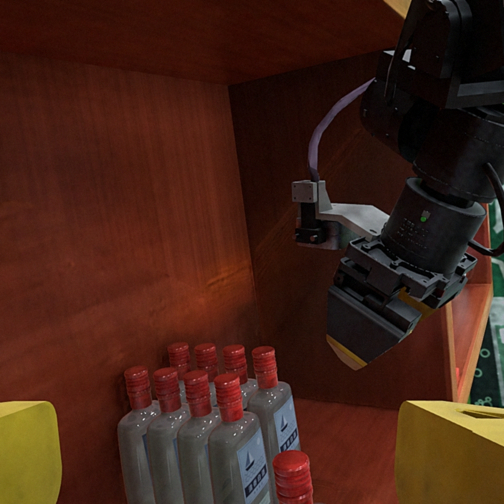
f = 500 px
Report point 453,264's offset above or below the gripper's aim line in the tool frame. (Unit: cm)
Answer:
4.5 centimeters down.
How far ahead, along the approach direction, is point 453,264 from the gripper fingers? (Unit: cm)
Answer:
26.5 centimeters.
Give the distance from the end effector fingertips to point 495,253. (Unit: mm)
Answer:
282 millimeters.
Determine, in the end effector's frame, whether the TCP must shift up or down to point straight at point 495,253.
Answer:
Down.
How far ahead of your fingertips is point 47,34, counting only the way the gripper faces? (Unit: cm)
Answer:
32.9 centimeters.
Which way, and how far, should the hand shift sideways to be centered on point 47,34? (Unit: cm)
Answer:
14.6 centimeters to the left.
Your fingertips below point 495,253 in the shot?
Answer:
Yes.
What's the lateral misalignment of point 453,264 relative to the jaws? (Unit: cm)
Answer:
14.0 centimeters to the right.
